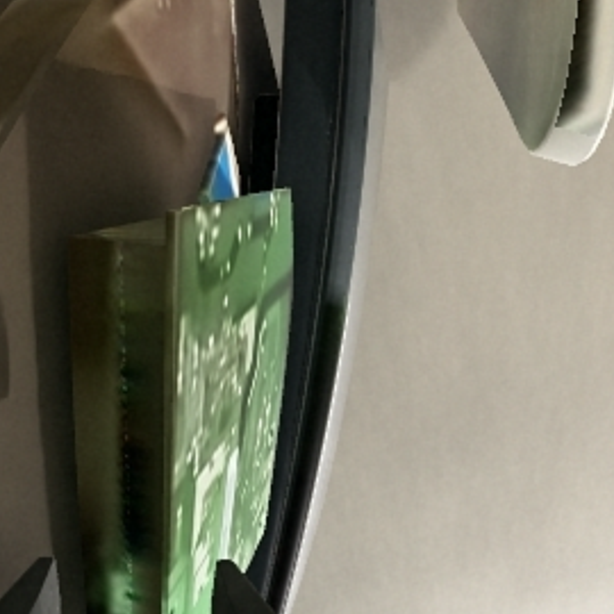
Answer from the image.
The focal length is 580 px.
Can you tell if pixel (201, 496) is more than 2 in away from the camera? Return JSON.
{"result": true}
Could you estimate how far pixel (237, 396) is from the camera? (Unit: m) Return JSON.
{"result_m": 0.15}
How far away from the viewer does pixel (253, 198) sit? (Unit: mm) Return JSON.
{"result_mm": 143}
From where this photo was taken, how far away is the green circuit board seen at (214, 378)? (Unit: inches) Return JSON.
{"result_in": 5}
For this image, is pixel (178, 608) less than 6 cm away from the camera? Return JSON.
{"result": false}
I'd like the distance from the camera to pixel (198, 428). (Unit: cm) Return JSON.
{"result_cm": 12}
